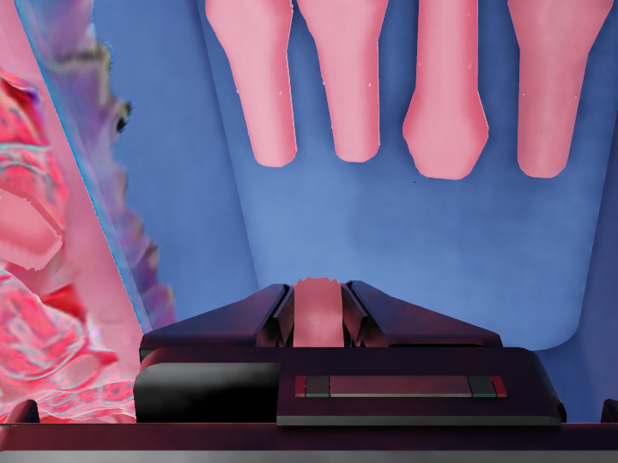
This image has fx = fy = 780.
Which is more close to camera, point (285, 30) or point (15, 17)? point (15, 17)
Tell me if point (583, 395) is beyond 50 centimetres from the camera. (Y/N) N
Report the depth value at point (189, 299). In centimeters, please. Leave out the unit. 30.9
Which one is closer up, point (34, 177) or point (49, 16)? point (49, 16)
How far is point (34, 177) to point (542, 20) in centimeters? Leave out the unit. 17.1
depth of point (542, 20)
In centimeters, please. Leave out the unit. 22.0
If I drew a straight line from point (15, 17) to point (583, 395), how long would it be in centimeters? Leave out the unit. 24.8
